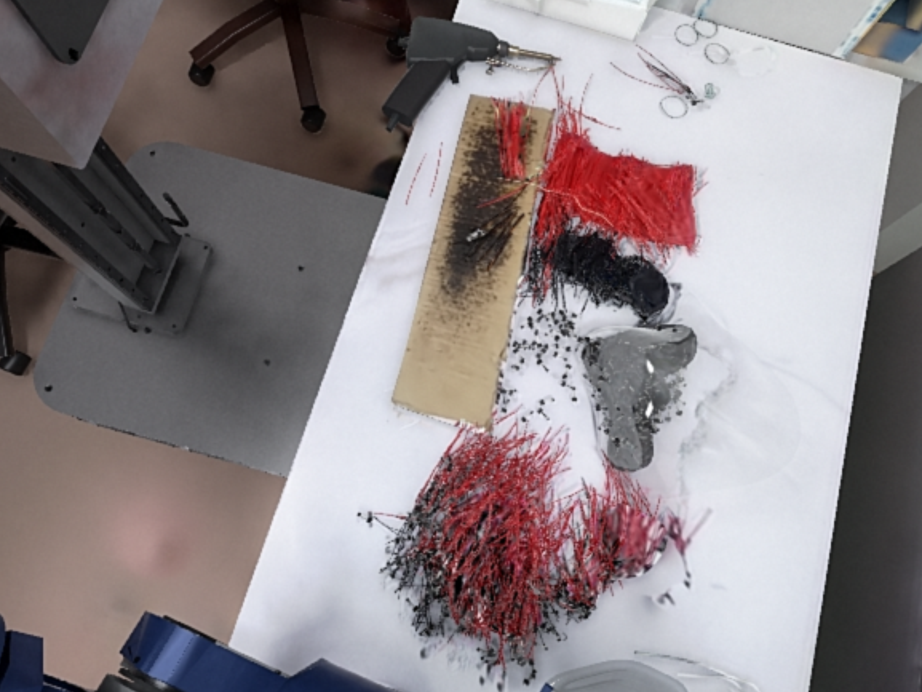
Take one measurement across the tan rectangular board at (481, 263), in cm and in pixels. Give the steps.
Physical size ≈ 11.2 cm
Opposite edges: (430, 254), (524, 272)
Apparent size = √((524 - 430)² + (272 - 254)²) = 96 px
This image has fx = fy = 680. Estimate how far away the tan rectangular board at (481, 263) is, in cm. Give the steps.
Depth = focal length · physical size / apparent size = 680 · 11.2 / 96 = 79.3 cm
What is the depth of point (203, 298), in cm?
116.5
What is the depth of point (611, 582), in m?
0.711
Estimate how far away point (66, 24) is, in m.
0.387
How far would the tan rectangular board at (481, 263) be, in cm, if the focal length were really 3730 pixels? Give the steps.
Depth = focal length · physical size / apparent size = 3730 · 11.2 / 96 = 435.2 cm
